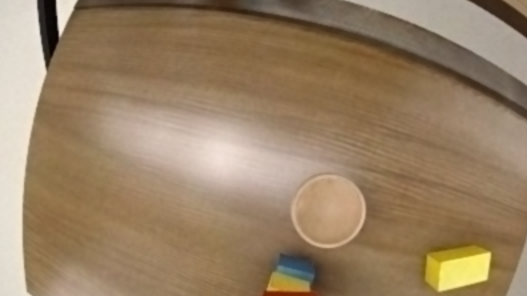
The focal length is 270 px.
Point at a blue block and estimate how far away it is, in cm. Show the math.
Pixel: (306, 268)
Endpoints: (276, 264), (314, 276)
Size in the image = √((314 − 276)² + (276 − 264)²) = 40 px
Physical size ≈ 3.1 cm
Distance from the camera = focal length × physical size / size in the image = 270 × 3.1 / 40 = 20.9 cm
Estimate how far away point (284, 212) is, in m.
0.22
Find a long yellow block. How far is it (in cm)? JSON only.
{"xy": [470, 263], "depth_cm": 19.9}
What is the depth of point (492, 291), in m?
0.23
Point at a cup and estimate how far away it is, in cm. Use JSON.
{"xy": [330, 207], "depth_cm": 19.8}
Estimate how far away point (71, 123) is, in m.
0.22
